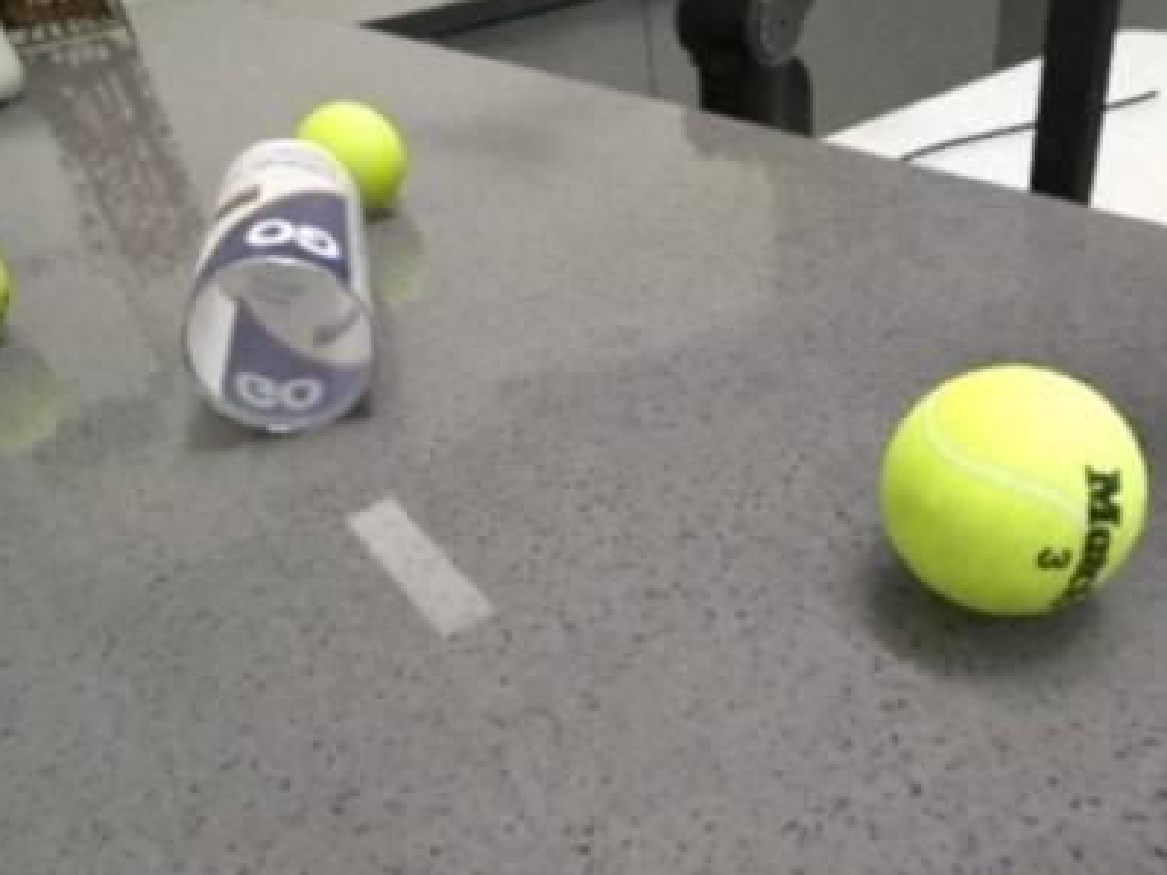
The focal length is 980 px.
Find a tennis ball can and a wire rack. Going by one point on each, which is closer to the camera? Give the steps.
Tennis ball can: pixel (282, 209), depth ≈ 42.2 cm
Wire rack: pixel (124, 21), depth ≈ 140.4 cm
Depths: 42.2 < 140.4
Closer to the camera: tennis ball can
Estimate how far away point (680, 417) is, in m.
0.38
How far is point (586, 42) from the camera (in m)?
1.52
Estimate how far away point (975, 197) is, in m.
0.54
